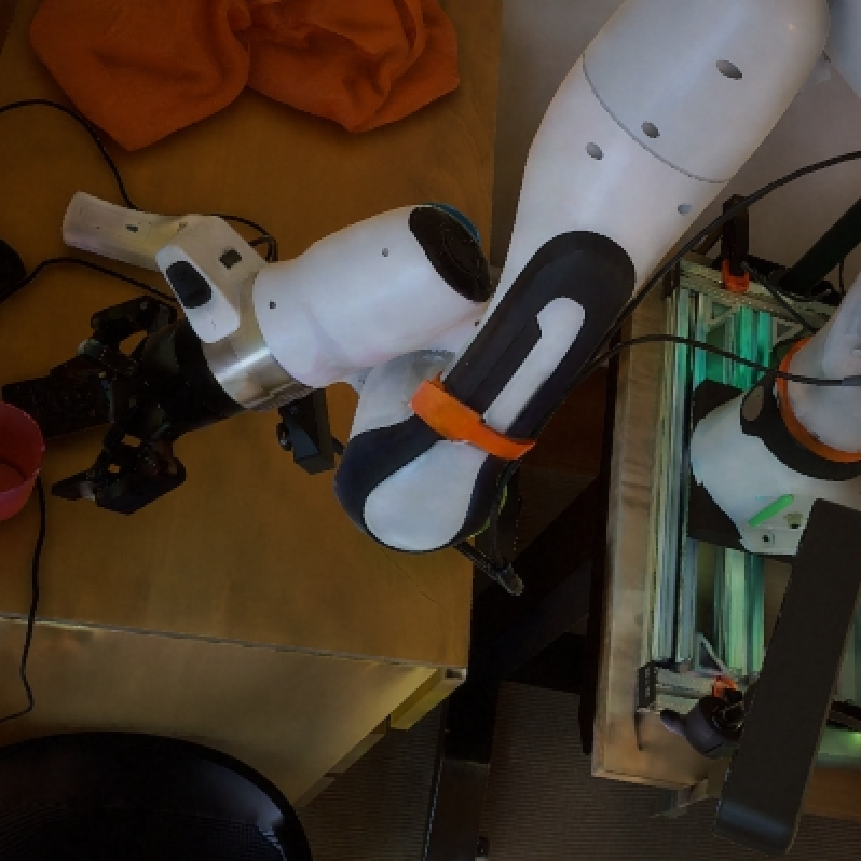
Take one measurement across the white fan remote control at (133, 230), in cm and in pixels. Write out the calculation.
True size ~ 4.8 cm
Edges: (127, 263), (137, 211)
Size in the image = sqrt((137 - 127)**2 + (263 - 211)**2) = 53 px
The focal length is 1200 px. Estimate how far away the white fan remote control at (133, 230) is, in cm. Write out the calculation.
Depth = focal length * true size / size in the image = 1200 * 4.8 / 53 = 108.7 cm
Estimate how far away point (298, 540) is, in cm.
101.8
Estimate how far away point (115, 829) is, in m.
1.148
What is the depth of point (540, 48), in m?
1.551
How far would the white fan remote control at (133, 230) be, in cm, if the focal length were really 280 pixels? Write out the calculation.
Depth = focal length * true size / size in the image = 280 * 4.8 / 53 = 25.4 cm
